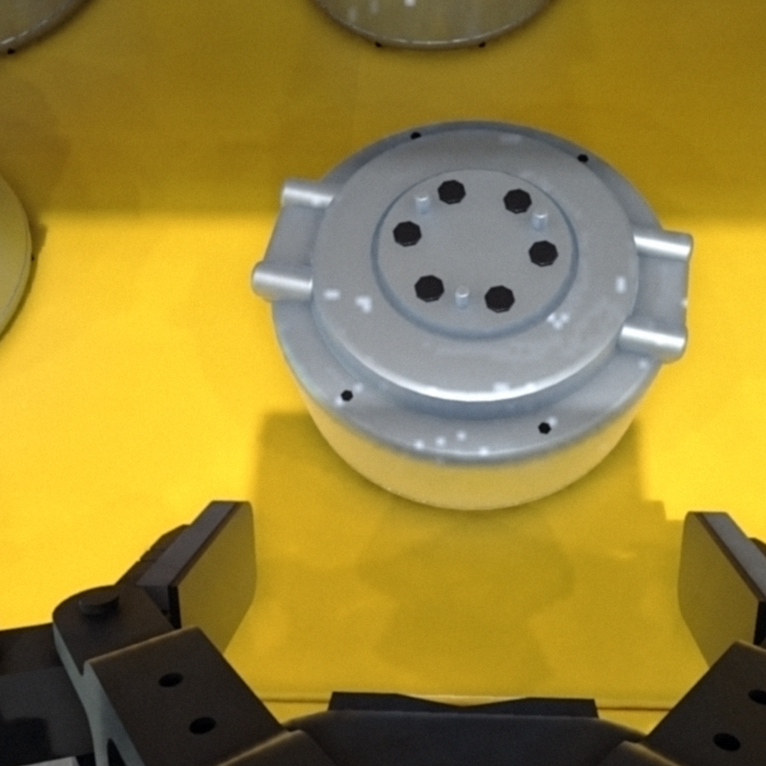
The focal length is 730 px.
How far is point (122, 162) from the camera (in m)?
0.229
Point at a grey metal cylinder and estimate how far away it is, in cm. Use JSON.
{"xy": [517, 277], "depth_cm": 15.5}
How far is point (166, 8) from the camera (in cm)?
25.7
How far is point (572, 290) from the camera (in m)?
0.156
